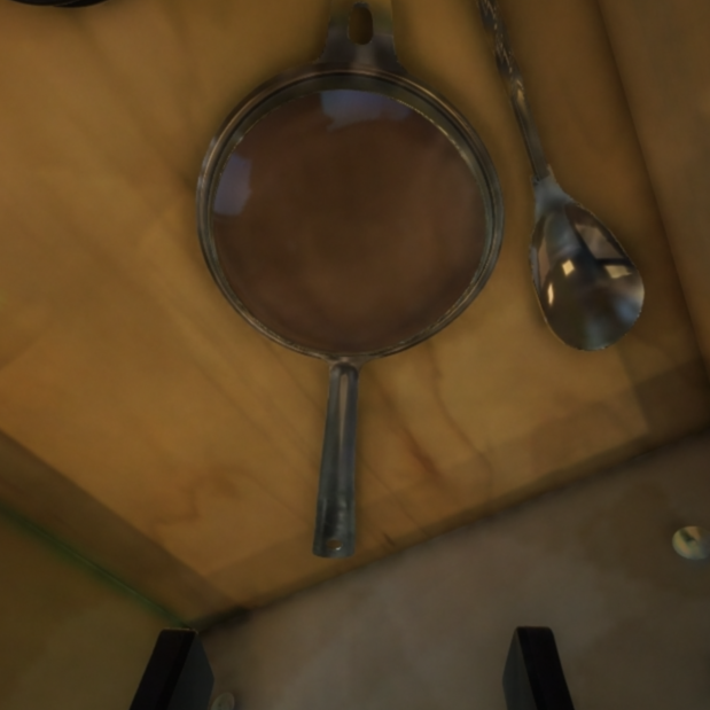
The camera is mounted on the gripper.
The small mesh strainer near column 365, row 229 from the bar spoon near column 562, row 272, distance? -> The small mesh strainer near column 365, row 229 and the bar spoon near column 562, row 272 sit about 6.0 centimeters from each other.
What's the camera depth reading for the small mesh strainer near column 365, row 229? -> The camera is separated from the small mesh strainer near column 365, row 229 by 11.3 centimeters.
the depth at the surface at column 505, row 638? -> The surface at column 505, row 638 is at a depth of 15.3 centimeters.
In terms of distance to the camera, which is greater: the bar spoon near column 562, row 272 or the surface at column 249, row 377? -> When the bar spoon near column 562, row 272 and the surface at column 249, row 377 are compared by camera distance, the farther is the surface at column 249, row 377.
